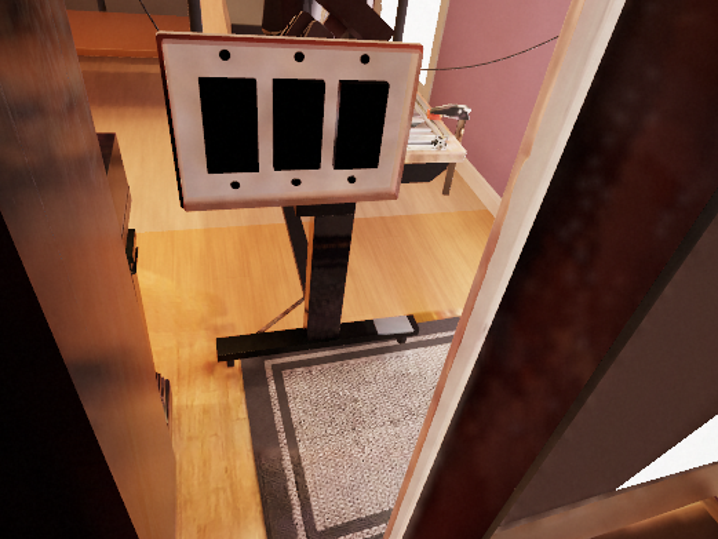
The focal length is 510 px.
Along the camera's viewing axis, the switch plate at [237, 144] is 357 millimetres out.
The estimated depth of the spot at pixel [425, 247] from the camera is 2189 millimetres.
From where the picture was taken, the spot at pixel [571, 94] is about 420 millimetres away.
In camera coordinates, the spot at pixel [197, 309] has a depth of 1788 millimetres.
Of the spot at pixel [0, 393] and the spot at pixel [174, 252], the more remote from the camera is the spot at pixel [174, 252].
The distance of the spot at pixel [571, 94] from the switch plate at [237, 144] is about 278 millimetres.
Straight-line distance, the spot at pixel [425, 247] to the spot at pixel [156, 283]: 1078 millimetres.
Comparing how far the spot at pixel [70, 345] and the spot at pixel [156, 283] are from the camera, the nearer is the spot at pixel [70, 345].
